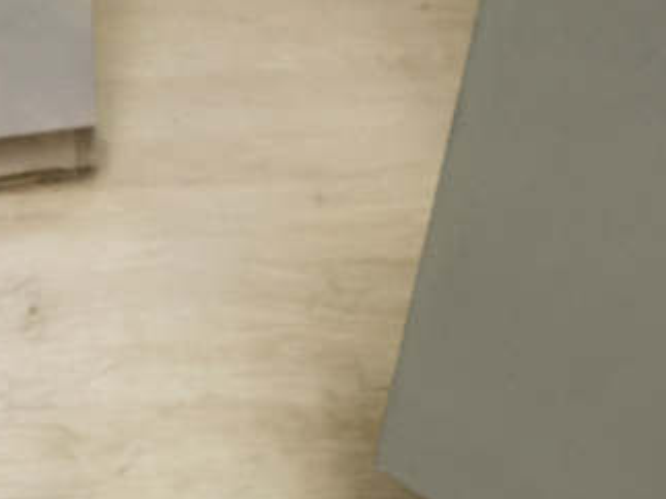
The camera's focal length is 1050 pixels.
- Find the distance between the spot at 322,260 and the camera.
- 51.0 cm
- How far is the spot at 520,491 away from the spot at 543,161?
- 8.8 cm
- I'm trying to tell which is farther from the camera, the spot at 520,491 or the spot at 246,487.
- The spot at 246,487
